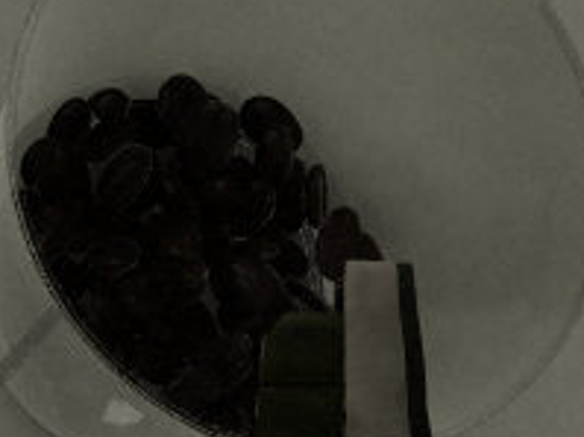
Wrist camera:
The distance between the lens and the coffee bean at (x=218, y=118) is 0.29 m.
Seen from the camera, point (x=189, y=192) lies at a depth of 0.30 m.
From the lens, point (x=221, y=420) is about 0.28 m away.
